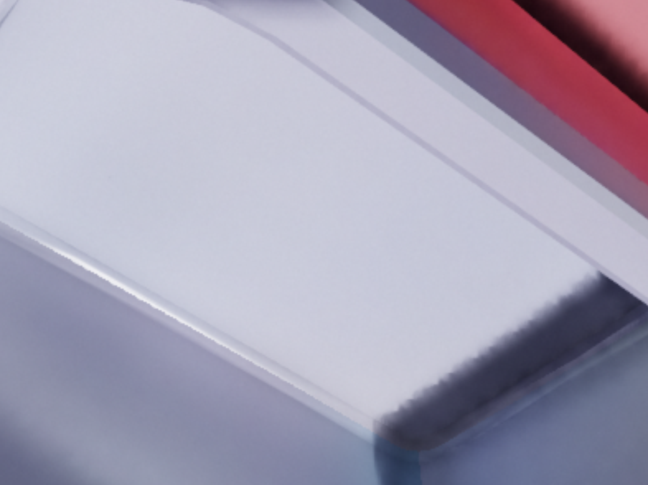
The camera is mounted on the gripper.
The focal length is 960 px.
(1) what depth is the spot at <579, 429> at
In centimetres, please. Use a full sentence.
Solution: The distance between the lens and the spot at <579, 429> is 61.6 cm.
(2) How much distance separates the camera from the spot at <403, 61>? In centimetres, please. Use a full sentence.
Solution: Measured from the camera, the spot at <403, 61> is 18.5 cm away.
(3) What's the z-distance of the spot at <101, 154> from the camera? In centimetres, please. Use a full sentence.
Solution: The spot at <101, 154> appears at a camera distance of 52.2 cm.
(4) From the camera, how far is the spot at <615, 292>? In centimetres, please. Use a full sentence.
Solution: The photo places the spot at <615, 292> at a depth of 60.0 cm.
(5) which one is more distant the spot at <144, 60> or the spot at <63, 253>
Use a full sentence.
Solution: Comparing the spot at <144, 60> with the spot at <63, 253>, the object at greater depth is the spot at <63, 253>.
